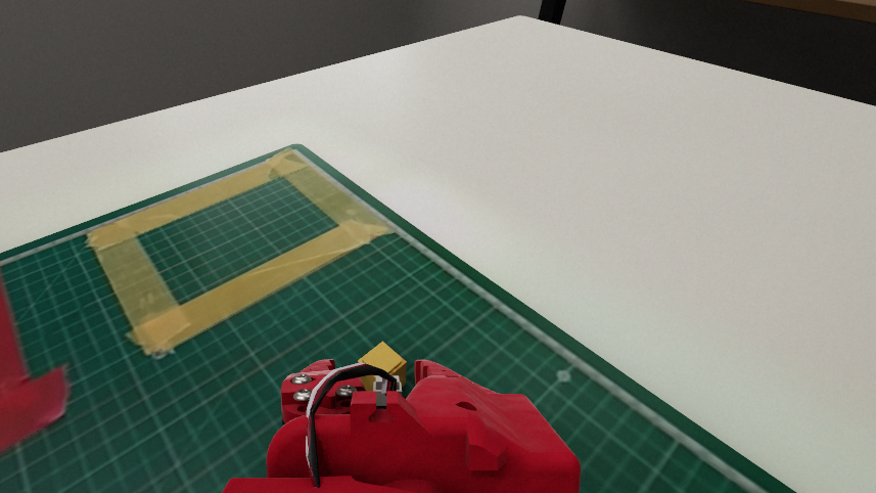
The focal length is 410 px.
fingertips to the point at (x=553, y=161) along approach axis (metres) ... 0.185
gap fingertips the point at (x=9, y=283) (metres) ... 0.232
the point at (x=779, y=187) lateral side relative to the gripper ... right
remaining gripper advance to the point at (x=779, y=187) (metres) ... 0.153
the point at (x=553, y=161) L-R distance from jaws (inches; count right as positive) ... 5.8
